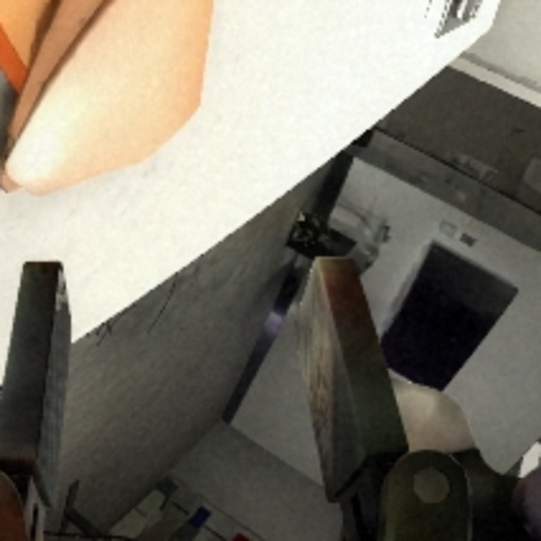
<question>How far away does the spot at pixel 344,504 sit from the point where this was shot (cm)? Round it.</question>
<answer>The spot at pixel 344,504 sits about 9 centimetres away.</answer>
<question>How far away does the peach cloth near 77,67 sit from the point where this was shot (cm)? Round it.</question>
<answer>The peach cloth near 77,67 sits about 12 centimetres away.</answer>
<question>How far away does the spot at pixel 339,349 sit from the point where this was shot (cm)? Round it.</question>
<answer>The spot at pixel 339,349 sits about 9 centimetres away.</answer>
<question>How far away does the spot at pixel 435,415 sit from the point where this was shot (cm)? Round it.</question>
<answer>The spot at pixel 435,415 sits about 9 centimetres away.</answer>
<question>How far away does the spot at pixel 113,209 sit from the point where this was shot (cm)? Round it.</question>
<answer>The spot at pixel 113,209 sits about 19 centimetres away.</answer>
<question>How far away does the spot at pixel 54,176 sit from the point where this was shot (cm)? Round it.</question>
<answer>The spot at pixel 54,176 sits about 14 centimetres away.</answer>
